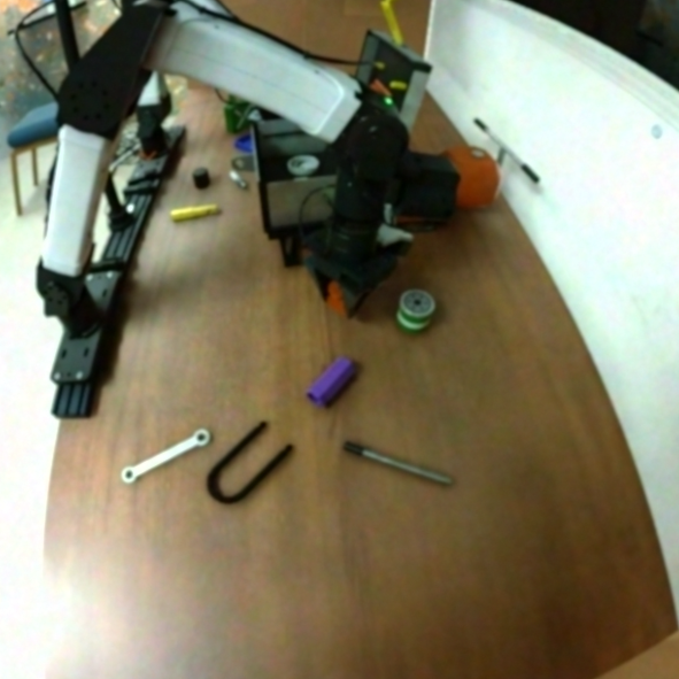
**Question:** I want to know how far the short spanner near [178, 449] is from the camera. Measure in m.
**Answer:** About 0.452 m.

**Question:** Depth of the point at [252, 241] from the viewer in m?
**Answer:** About 0.675 m.

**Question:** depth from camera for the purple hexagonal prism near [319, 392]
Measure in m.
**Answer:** About 0.484 m.

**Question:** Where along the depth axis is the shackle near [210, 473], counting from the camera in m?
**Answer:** About 0.434 m.

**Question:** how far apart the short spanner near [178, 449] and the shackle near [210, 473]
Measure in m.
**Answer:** About 0.054 m.

